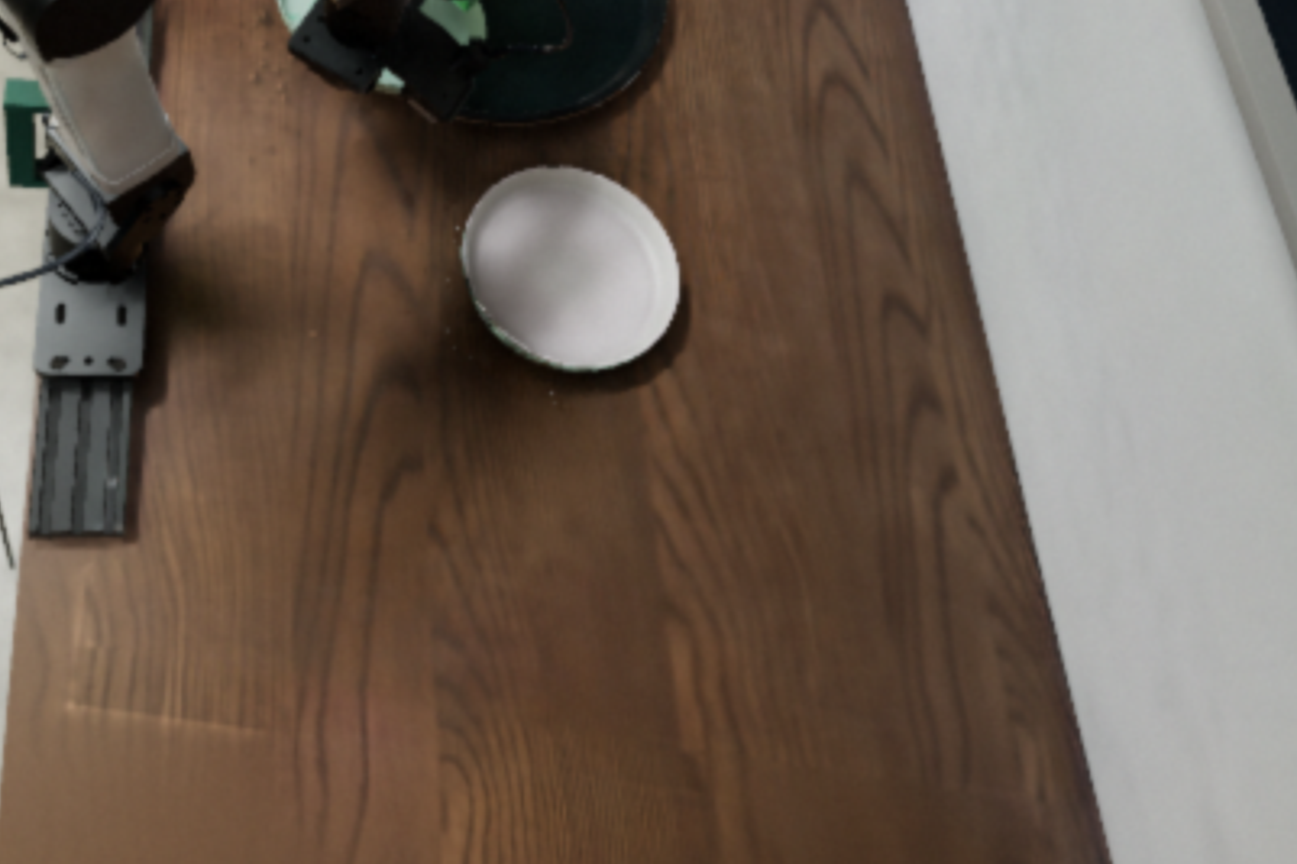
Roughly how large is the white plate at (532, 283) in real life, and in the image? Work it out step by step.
Actual span ≈ 18.3 cm
Opposite edges: (491, 189), (647, 345)
Span in pixels = √((647 − 491)² + (345 − 189)²) = 221 px
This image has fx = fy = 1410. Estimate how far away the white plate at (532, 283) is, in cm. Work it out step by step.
Distance = focal length × actual span ÷ span in pixels = 1410 × 18.3 ÷ 221 = 116.8 cm
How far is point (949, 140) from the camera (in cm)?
138.8
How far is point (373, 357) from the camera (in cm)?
108.7
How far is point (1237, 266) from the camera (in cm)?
102.1
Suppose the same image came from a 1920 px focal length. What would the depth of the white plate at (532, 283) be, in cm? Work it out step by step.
Distance = focal length × actual span ÷ span in pixels = 1920 × 18.3 ÷ 221 = 159.0 cm
